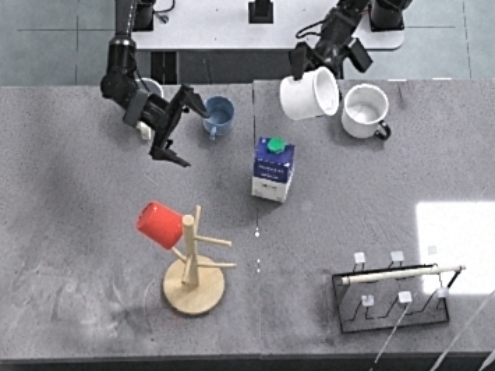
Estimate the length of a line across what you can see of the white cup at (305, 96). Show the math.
Physical span ≈ 12.3 cm
Edge pixels: (281, 104), (337, 88)
Apparent span = √((337 − 281)² + (104 − 88)²) = 58 px
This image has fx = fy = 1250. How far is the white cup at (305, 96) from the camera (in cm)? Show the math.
Distance = focal length × physical span / apparent span = 1250 × 12.3 / 58 = 265.1 cm
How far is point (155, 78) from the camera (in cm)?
365.8
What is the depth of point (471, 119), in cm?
278.3
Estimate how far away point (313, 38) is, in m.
2.98
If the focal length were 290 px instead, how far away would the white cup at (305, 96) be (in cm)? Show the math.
Distance = focal length × physical span / apparent span = 290 × 12.3 / 58 = 61.5 cm
